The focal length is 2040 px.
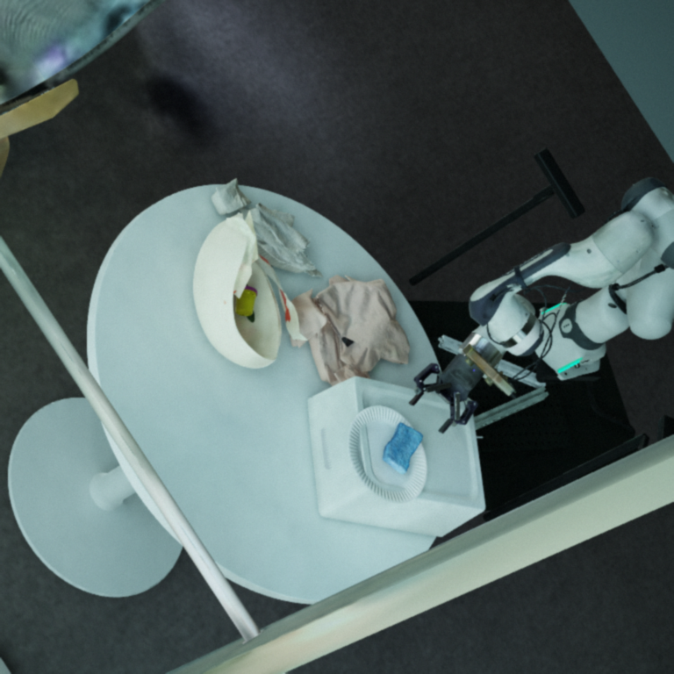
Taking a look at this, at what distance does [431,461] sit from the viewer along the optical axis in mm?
4542

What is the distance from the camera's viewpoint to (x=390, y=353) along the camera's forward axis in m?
4.796

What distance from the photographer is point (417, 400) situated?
4475 millimetres

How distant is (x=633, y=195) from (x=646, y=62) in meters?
1.497

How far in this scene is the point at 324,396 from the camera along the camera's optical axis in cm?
454.8

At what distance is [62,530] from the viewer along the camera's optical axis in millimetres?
4942

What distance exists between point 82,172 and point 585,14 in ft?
9.116

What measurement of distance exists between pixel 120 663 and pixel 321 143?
1.876 metres

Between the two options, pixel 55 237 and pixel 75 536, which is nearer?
pixel 75 536

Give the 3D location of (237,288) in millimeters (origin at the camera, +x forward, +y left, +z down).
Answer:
(4407, 215, -105)

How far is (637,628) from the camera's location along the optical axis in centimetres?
615.9

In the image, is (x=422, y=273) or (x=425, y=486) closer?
(x=425, y=486)

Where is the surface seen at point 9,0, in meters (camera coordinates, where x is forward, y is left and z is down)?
(4.812, 0.774, -0.794)

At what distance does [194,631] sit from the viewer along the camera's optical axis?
16.723 feet

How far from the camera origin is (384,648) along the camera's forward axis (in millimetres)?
5479

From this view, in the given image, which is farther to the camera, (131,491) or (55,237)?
(55,237)

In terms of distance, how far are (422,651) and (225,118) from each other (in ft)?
5.320
